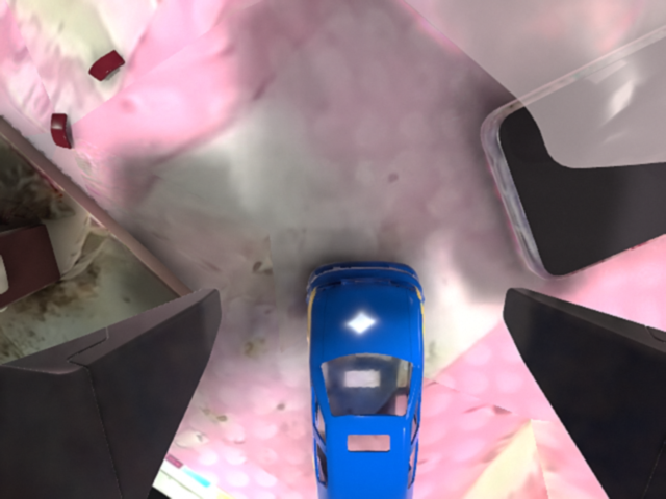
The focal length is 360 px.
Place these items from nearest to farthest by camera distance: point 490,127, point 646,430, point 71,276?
1. point 646,430
2. point 490,127
3. point 71,276

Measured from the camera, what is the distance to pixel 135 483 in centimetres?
7.0

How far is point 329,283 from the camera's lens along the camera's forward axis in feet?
0.499

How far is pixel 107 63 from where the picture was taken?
138mm

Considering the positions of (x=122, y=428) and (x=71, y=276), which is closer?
(x=122, y=428)

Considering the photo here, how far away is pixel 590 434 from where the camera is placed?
7.7cm

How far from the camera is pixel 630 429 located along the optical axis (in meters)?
0.068

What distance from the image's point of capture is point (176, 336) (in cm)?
8.2

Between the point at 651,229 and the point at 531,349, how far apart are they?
0.096m

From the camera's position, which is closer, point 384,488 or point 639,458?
point 639,458

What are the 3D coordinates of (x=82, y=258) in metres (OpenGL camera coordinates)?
(-0.108, -0.004, -0.155)

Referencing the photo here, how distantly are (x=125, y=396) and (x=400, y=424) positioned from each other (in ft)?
0.357

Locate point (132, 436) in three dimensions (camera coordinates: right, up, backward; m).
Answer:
(-0.038, -0.035, -0.068)

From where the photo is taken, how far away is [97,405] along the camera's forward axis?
0.194ft

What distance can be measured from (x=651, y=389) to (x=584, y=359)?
0.047ft

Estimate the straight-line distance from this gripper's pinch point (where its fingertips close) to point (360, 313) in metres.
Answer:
0.038

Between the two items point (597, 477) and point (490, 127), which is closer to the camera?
point (597, 477)

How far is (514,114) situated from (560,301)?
2.96 inches

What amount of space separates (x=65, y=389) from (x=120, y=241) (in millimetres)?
115

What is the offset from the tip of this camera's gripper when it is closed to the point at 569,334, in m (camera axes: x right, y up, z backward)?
(0.044, -0.002, 0.028)

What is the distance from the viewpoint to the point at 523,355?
0.321ft

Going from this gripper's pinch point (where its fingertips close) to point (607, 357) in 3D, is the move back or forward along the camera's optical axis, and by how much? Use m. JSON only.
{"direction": "back", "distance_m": 0.038}

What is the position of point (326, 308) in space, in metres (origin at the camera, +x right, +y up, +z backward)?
(-0.003, -0.024, -0.147)

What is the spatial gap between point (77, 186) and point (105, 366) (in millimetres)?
127

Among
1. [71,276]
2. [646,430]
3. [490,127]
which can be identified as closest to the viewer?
[646,430]

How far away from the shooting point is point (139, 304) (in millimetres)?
161

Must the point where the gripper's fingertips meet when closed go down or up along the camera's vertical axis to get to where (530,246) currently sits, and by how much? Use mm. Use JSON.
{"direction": "up", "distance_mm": 18}
